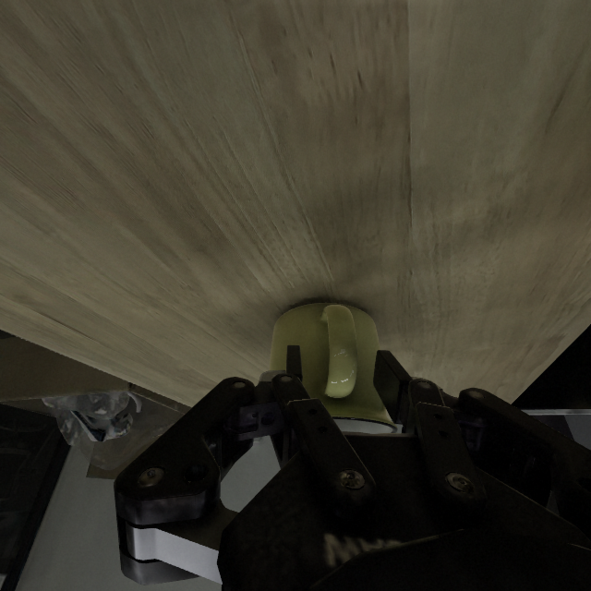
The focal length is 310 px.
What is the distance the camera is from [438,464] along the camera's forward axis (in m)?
0.078

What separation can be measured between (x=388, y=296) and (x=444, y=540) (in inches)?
7.74

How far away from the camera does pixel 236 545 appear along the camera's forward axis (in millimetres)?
63

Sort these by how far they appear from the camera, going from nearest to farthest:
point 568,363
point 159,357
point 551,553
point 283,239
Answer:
1. point 551,553
2. point 283,239
3. point 159,357
4. point 568,363

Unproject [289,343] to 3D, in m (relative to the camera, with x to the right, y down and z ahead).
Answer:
(-0.004, 0.034, 0.219)

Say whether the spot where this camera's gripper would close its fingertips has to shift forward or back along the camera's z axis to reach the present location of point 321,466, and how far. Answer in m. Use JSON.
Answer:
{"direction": "back", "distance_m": 0.099}

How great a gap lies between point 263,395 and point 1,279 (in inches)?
9.01

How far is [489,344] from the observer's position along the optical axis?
292 mm

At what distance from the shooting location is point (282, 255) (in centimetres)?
19.1

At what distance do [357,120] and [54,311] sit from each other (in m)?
0.280

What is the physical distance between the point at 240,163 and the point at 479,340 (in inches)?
10.36

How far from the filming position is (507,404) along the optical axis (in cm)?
11.6

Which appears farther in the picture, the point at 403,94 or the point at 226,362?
the point at 226,362

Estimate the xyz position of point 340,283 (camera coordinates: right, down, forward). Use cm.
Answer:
(3.1, -0.8, 21.5)

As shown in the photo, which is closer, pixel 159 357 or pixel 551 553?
pixel 551 553

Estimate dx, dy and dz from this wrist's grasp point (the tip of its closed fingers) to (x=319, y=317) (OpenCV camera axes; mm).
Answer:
(-6, -23, 43)

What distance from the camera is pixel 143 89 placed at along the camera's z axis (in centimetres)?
11.4

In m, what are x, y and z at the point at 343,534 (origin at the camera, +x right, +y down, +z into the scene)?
(0.010, 0.050, 0.065)

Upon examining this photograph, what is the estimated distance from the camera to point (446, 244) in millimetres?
179

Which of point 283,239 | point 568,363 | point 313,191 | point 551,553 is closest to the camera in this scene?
point 551,553

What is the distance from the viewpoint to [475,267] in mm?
196

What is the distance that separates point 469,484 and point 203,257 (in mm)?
172

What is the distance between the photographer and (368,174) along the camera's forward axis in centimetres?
14.2

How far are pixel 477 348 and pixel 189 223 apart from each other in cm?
28.5

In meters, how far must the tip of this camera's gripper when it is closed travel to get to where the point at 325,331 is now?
0.041

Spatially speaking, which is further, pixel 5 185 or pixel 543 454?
pixel 5 185

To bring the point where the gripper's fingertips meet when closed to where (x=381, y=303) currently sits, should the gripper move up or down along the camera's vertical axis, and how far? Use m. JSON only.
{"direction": "up", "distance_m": 0.032}
